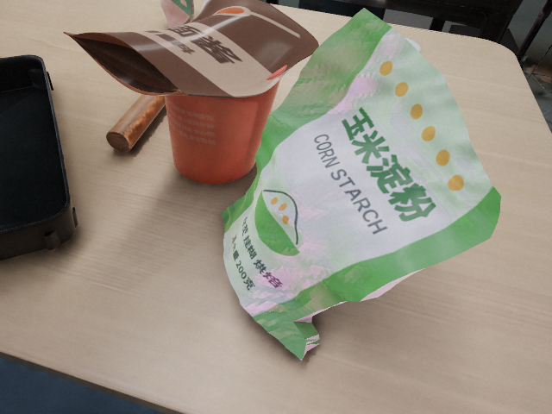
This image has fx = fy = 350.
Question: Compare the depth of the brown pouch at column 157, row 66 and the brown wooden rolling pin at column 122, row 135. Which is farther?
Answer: the brown wooden rolling pin

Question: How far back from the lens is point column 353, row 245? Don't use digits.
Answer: two hundred five millimetres

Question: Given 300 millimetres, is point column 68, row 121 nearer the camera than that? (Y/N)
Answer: N

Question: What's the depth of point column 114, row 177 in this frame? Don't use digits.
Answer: three hundred forty-six millimetres

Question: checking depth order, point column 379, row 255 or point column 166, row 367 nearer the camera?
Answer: point column 379, row 255

